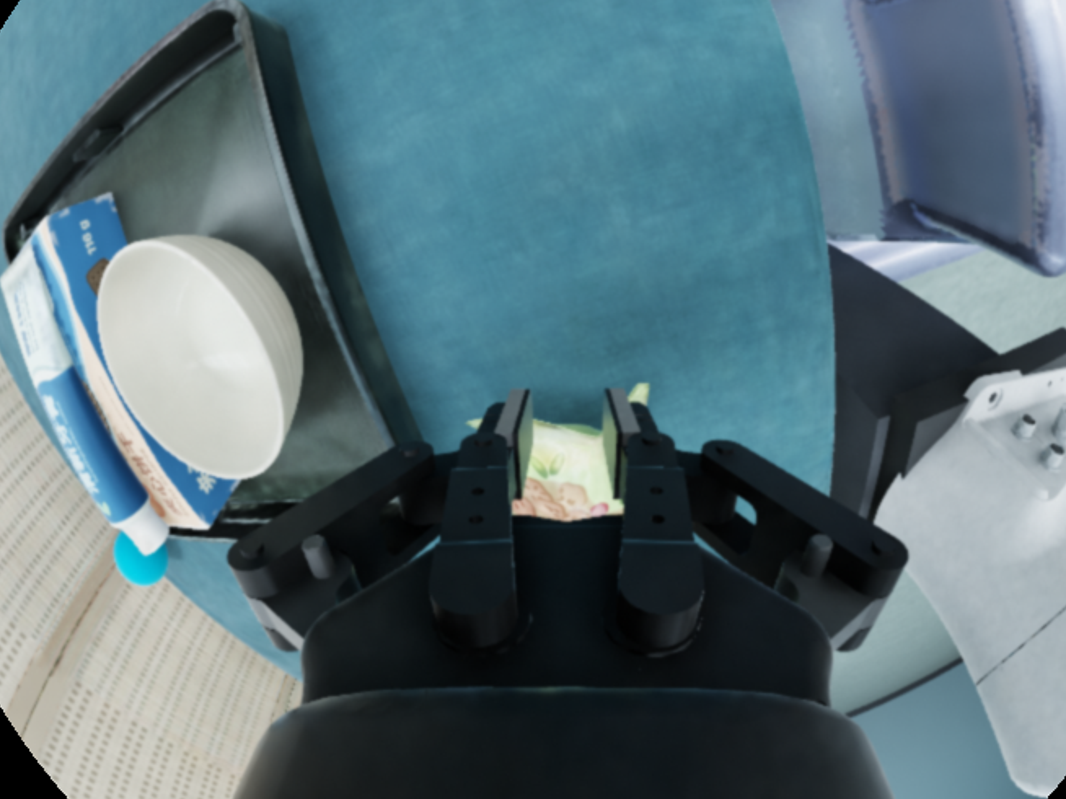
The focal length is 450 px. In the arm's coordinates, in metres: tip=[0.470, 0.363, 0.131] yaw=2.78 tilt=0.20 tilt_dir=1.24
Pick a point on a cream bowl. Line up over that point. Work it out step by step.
Cream bowl: at (183, 351)
Going straight down, the gripper lands at: (566, 341)
Error right in the image ≈ -0.208 m
Error up in the image ≈ 0.010 m, ignoring height (the point only appears below the landing spot because of the viewpoint)
Image right, in the arm's axes = (cos(yaw), sin(yaw)) = (cos(2.78), sin(2.78)) = (-0.935, 0.354)
Image up, in the arm's axes = (-sin(yaw), cos(yaw)) = (-0.354, -0.935)
Move = error right · image right + error up · image up = -0.208 · (-0.935, 0.354) + 0.010 · (-0.354, -0.935) = (0.191, -0.083) m
Target = tip + move = (0.470, 0.363) + (0.191, -0.083) = (0.661, 0.280) m
Length of the move = √(0.191² + (-0.083)²) = 0.208 m
Lined up already (within 0.02 m)? 0.208 ≥ 0.02, so no
